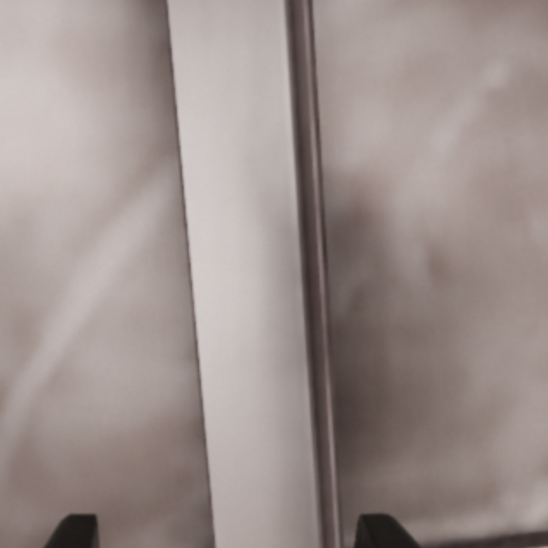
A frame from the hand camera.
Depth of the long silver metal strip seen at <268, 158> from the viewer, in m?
about 0.165 meters
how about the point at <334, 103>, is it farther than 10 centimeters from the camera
yes
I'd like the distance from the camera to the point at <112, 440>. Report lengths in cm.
about 19.2 centimeters
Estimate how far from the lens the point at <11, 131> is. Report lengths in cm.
about 18.1 centimeters
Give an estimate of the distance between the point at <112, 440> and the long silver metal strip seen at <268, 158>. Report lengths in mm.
about 62 millimeters
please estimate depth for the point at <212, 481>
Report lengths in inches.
about 6.8 inches
